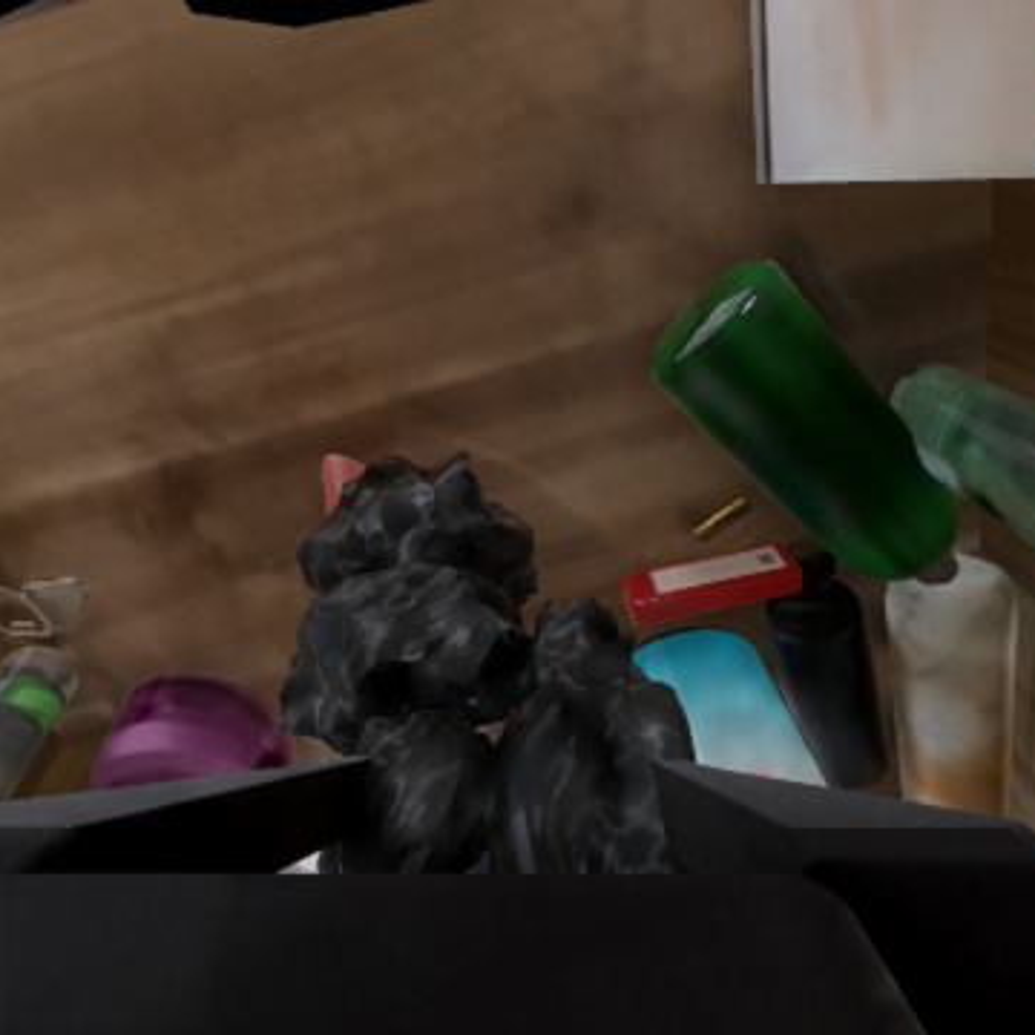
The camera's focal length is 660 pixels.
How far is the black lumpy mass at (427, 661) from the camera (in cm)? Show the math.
Actual size ~ 6.6 cm
Edges: (290, 661), (634, 661)
Size in the image = 634 - 290 = 344 px
Distance from the camera = focal length * actual size / size in the image = 660 * 6.6 / 344 = 12.7 cm
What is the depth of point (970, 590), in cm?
23.2
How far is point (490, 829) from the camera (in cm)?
9.3
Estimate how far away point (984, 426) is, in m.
0.18
